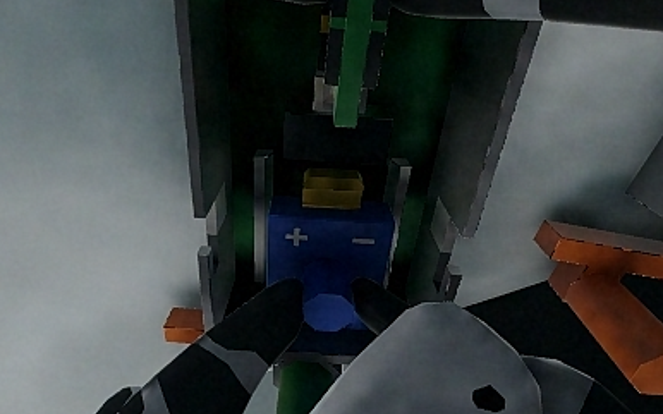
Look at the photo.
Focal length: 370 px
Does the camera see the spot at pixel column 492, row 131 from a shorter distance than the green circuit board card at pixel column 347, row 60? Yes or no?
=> No.
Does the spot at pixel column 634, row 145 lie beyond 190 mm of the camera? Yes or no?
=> No.
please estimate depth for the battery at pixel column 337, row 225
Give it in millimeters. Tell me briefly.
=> Estimated at 98 mm.
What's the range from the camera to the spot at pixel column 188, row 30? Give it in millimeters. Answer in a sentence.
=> It's 65 mm away.
